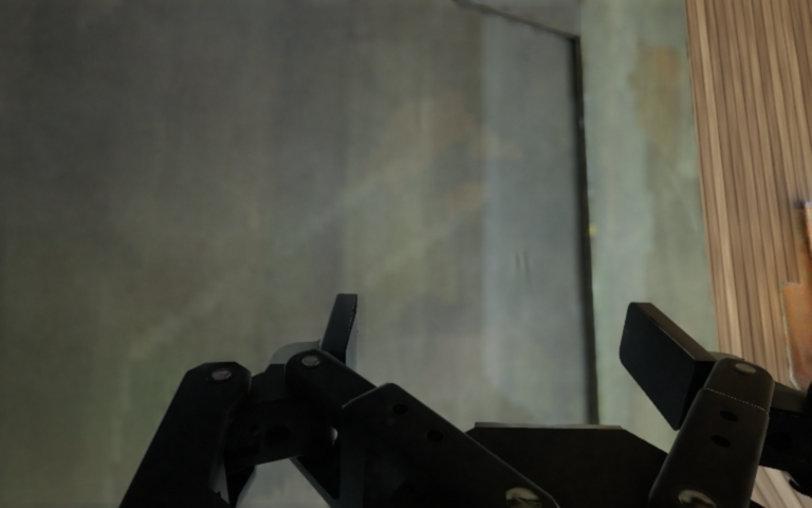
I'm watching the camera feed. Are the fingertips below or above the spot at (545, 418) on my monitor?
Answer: The fingertips appear above the spot at (545, 418) in the image.
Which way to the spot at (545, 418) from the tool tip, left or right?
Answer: Should be right.
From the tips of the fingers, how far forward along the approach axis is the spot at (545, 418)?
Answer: Around 3.1 inches to go.
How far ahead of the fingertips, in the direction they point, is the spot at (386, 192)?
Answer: Around 4.6 inches to go.
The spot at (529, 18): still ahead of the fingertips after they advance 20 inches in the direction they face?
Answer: nope
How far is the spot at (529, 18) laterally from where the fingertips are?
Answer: Probably 2.3 inches right.
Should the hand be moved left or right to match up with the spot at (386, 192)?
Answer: The answer is left.
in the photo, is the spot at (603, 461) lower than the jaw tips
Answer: Yep.
